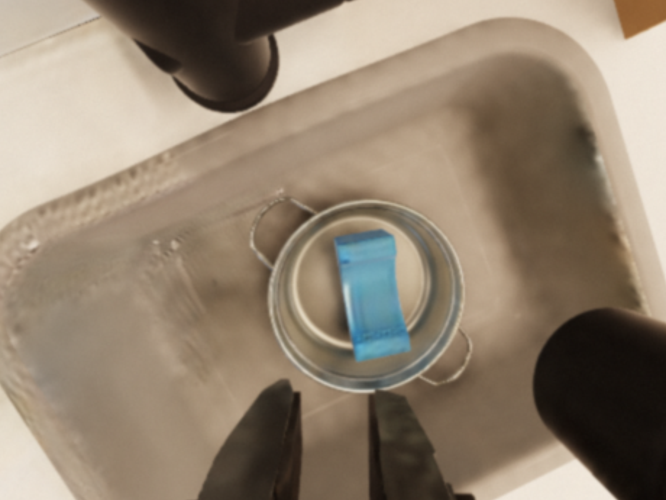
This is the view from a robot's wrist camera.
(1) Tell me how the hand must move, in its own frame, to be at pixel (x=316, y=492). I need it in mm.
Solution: 10 millimetres left, 72 millimetres down, 35 millimetres forward
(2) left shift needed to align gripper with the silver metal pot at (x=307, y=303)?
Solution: yes
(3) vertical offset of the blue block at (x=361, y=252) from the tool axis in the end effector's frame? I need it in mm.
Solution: 42 millimetres up
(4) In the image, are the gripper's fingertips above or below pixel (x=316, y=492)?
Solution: above
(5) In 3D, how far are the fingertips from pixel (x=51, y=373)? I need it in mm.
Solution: 104 millimetres
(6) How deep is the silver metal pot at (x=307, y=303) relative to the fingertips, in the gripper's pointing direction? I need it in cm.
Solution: 8.0 centimetres
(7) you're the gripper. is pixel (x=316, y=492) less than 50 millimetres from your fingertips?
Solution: no
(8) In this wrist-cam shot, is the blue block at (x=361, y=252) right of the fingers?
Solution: yes
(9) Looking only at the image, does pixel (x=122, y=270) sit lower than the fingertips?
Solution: no
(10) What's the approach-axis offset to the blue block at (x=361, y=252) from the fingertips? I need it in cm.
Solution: 5.6 centimetres
